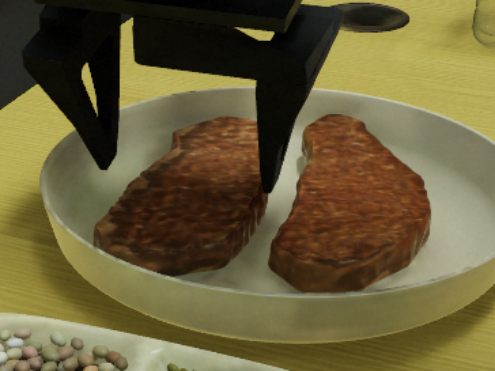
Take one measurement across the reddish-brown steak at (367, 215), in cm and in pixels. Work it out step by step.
Physical size ≈ 6.0 cm
Endpoints: (295, 195), (429, 233)
Size in the image = sqrt((429 - 295)^2 + (233 - 195)^2) = 139 px
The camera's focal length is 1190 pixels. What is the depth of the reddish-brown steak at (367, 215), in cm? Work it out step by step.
Distance = focal length * physical size / size in the image = 1190 * 6.0 / 139 = 51.4 cm
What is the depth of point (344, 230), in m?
0.504
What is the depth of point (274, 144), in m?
0.489
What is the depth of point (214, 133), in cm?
59.2
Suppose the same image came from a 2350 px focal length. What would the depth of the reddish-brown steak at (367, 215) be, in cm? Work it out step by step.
Distance = focal length * physical size / size in the image = 2350 * 6.0 / 139 = 101.4 cm
